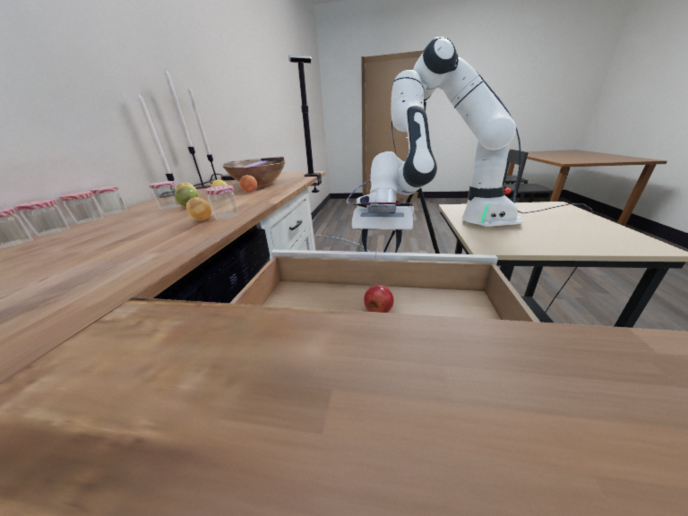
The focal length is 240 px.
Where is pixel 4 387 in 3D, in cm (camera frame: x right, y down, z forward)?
(-39.3, 15.0, 28.3)

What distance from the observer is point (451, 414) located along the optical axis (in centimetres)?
23.1

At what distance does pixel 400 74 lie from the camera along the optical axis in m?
0.82

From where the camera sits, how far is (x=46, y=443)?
0.744 ft

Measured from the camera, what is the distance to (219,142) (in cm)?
161.9

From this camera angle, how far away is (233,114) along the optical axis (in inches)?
68.79

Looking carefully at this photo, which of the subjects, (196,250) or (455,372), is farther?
(196,250)

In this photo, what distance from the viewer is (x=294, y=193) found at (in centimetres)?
114.9

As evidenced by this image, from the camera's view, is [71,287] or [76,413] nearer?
[76,413]

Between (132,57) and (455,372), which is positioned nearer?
(455,372)

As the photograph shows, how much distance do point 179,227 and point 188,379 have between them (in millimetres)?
642

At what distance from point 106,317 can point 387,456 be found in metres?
0.46

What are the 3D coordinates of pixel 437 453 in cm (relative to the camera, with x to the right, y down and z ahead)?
(7.8, 16.3, 20.4)

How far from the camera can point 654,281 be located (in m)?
0.79

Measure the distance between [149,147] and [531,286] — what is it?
7.049 ft

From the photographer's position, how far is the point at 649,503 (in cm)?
17.1
